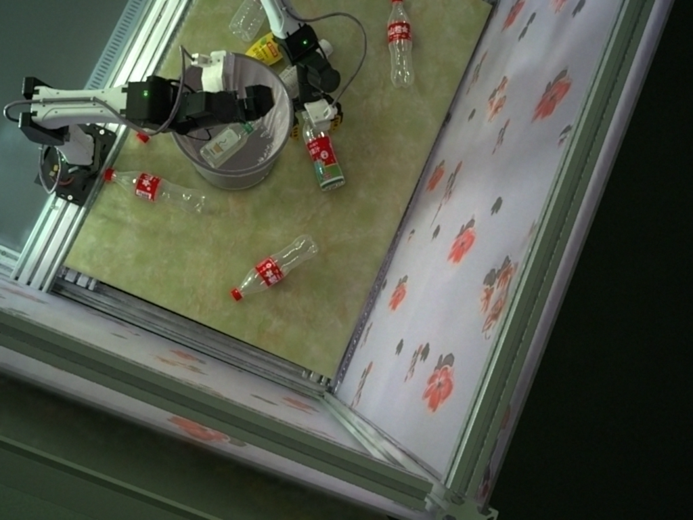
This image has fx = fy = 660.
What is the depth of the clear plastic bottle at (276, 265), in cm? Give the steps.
Physical span ≈ 22.4 cm
Endpoints: (237, 293), (313, 241)
Span in the image = √((313 - 237)² + (293 - 241)²) = 92 px
Distance from the camera = focal length × physical span / span in the image = 660 × 22.4 / 92 = 160.7 cm
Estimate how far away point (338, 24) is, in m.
1.75
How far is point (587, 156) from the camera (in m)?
0.73
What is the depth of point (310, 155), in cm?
167.3
